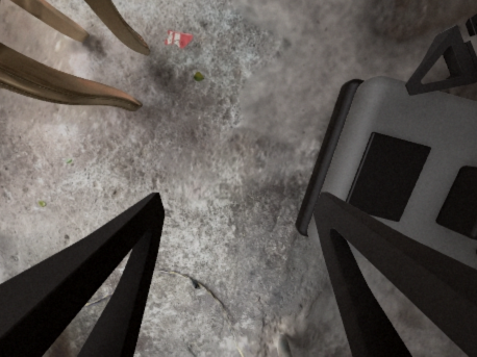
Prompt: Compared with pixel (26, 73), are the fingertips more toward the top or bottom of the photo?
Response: bottom

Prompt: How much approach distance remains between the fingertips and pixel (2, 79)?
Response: approx. 199 mm

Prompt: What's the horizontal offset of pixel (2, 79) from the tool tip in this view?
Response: 285 mm to the left

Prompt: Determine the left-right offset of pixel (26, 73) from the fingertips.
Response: 268 mm to the left

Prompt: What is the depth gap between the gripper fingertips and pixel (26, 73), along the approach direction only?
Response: approx. 217 mm

